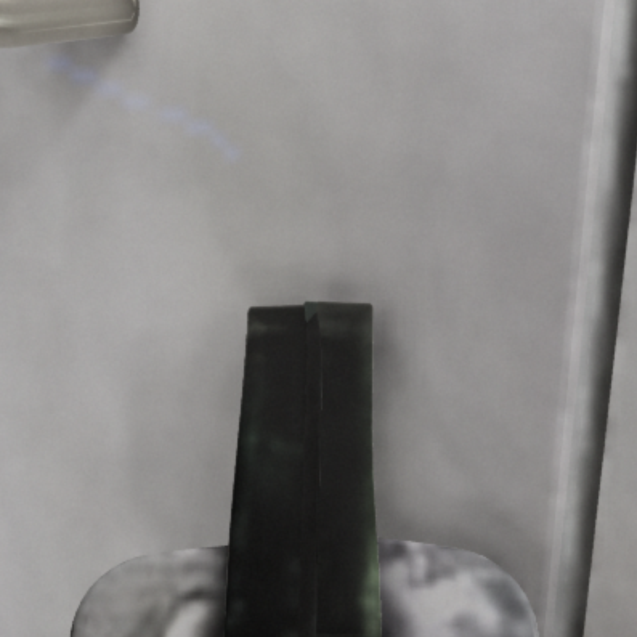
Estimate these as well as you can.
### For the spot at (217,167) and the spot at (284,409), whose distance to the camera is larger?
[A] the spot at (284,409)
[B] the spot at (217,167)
B

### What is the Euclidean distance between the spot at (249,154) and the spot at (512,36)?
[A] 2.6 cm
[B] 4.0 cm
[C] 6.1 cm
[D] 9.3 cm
B

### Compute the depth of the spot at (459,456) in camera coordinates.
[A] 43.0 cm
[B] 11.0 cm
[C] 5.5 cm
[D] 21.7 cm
B

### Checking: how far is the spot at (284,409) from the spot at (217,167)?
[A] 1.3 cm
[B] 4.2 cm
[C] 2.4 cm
B

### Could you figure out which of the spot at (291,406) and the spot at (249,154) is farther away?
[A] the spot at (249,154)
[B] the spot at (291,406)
A

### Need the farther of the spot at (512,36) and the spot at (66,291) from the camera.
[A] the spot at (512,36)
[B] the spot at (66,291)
B

